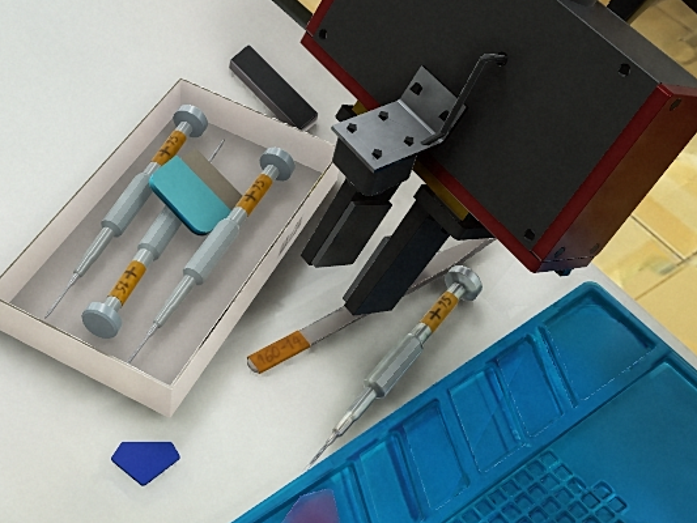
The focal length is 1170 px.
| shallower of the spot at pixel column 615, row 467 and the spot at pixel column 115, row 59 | the spot at pixel column 615, row 467 |
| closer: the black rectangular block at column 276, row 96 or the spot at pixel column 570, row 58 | the spot at pixel column 570, row 58 |
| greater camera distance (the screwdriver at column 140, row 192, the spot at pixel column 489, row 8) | the screwdriver at column 140, row 192 |
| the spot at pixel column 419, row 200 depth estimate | 47.3cm |
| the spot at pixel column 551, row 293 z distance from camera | 57.9cm |
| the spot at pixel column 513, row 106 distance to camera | 44.1cm |
